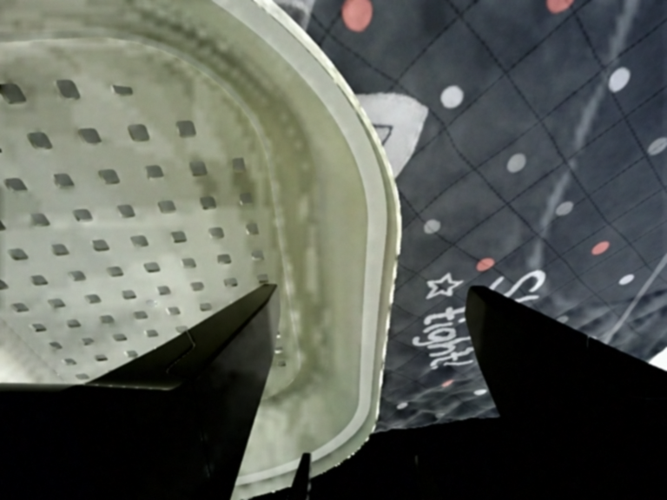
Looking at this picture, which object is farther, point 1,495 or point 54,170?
point 54,170

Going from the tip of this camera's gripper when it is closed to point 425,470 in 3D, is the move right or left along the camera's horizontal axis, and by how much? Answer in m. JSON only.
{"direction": "right", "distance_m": 0.032}

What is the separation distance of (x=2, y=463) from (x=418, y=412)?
0.338m

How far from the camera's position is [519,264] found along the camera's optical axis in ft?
0.705

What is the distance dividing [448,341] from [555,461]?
7.79 inches

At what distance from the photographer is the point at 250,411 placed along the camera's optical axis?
86mm

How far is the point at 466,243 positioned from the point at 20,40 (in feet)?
0.635

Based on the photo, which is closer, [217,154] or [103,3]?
[103,3]

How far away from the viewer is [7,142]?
12.8 cm

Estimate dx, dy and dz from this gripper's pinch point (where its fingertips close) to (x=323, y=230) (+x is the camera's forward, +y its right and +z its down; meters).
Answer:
(0.057, -0.016, -0.024)

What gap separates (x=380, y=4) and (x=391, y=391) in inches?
10.33

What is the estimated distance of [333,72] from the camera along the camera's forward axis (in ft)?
0.270

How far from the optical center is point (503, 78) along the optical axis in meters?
0.144

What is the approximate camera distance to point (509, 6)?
0.127 metres

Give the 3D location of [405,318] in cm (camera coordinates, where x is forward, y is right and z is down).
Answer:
(23.7, 4.5, 4.3)

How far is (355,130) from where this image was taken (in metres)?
0.102

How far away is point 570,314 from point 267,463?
9.14 inches

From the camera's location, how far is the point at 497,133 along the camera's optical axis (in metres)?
0.158

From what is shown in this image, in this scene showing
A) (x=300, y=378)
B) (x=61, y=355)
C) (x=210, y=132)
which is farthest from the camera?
(x=300, y=378)

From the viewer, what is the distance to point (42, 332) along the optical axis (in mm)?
192

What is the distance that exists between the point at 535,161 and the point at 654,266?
138 millimetres

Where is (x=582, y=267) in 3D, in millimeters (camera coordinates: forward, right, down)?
(228, 150, 11)

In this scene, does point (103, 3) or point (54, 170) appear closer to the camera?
point (103, 3)

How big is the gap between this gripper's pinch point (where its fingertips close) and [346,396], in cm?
14.2

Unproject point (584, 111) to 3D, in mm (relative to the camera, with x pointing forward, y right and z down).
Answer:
(156, 103, -57)

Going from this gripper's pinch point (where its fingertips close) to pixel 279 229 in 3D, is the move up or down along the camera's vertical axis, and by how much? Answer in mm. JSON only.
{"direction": "up", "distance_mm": 24}

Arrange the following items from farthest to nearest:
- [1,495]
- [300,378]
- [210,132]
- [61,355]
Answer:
[300,378], [61,355], [210,132], [1,495]
